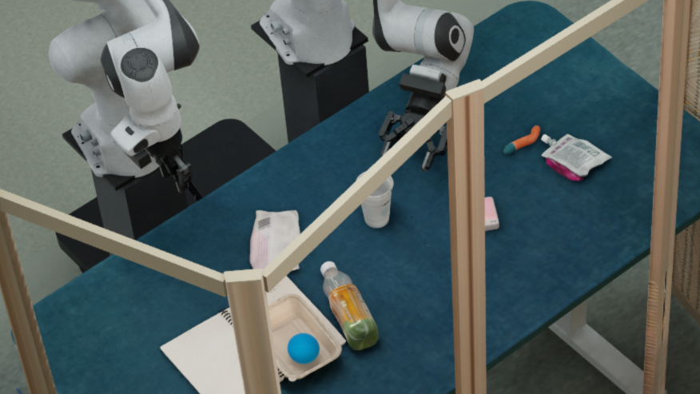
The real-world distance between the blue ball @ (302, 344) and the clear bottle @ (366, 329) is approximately 0.13 metres.
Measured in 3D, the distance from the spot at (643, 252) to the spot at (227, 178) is 1.31 metres.
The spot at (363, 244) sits 4.47 metres from the camera.
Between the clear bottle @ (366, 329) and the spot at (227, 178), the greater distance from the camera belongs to the spot at (227, 178).
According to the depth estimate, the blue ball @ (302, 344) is 4.22 metres from the camera.
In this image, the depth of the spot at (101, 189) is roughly 4.73 metres.
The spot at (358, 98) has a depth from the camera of 4.94 metres.
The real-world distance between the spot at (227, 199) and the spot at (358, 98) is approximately 0.51 metres.
